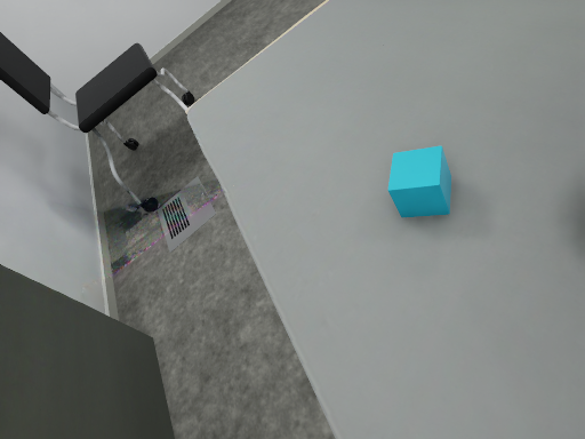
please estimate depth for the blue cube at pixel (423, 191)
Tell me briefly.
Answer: Around 314 mm.
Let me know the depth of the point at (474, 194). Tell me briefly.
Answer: About 331 mm.
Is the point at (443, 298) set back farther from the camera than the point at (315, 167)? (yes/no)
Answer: no
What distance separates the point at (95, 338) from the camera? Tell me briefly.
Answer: About 1228 mm from the camera.
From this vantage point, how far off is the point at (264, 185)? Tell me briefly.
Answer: The point at (264, 185) sits about 464 mm away.
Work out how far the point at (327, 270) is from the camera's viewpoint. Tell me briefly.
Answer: Approximately 358 mm.
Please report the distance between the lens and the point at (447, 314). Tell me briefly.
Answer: Depth: 288 mm.
